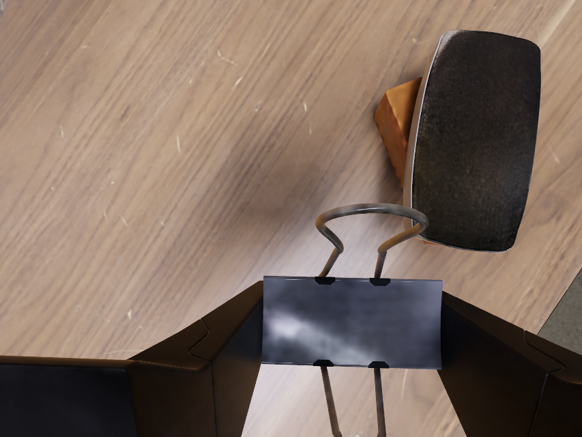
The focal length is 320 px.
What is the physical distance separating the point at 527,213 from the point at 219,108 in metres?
0.234

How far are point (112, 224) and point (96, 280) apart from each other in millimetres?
42

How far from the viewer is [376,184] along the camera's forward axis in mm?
225

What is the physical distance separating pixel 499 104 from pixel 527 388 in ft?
0.478

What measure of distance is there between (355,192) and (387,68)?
9.5cm

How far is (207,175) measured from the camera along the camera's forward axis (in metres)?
0.233

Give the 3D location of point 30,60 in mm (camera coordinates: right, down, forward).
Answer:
(-197, -120, 247)

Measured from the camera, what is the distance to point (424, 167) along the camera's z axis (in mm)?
157

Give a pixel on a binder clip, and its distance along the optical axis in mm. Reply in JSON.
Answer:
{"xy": [296, 333], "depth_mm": 90}

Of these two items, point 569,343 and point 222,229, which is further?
point 569,343

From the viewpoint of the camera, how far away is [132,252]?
23.3cm

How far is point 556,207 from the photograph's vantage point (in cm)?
21.6

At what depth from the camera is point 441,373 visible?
8.9 centimetres

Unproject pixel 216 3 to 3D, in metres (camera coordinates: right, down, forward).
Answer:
(-0.056, -0.163, 0.241)

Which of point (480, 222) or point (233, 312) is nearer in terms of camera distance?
point (233, 312)

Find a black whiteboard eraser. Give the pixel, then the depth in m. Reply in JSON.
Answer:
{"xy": [464, 171], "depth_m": 0.155}

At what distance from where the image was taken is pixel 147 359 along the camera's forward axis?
5.8 centimetres

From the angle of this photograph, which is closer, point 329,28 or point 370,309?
point 370,309

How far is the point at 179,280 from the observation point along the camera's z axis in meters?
0.230
